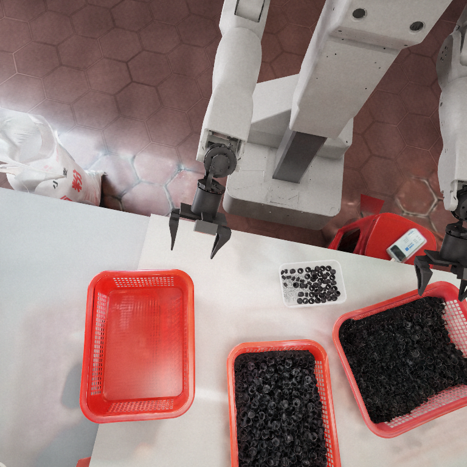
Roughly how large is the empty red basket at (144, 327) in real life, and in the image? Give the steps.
Actual span ≈ 34.6 cm
Edge pixels: (137, 270), (137, 421)
Span in pixels = 421 − 270 = 151 px
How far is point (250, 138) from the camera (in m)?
1.592
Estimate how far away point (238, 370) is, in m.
0.929
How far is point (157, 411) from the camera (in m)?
0.844
